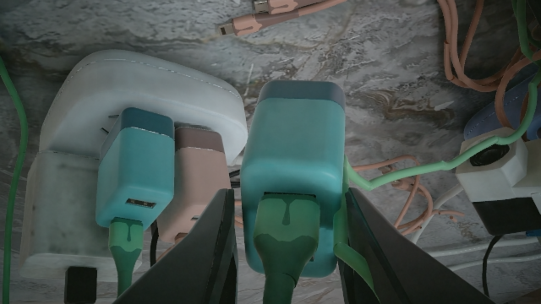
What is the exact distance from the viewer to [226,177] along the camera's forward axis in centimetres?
26.6

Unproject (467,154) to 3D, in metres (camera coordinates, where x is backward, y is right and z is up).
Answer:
(-0.236, 0.084, -0.001)

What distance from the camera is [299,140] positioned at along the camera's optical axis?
141 mm

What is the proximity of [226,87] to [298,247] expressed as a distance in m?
0.18

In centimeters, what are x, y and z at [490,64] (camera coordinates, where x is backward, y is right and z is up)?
(-33.0, 13.3, 5.3)

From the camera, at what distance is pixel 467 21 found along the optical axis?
0.969 ft

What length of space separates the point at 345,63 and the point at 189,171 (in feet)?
0.36

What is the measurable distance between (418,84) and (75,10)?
20.0cm

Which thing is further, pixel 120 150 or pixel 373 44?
pixel 373 44

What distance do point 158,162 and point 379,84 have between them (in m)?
0.15

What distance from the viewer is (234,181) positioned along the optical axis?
1.294 feet

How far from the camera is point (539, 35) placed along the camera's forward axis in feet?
0.88

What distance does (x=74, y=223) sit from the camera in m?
0.26

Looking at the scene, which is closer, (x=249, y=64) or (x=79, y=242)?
(x=79, y=242)

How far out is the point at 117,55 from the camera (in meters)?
0.26

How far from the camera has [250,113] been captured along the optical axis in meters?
0.33

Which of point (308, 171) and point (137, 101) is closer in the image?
point (308, 171)
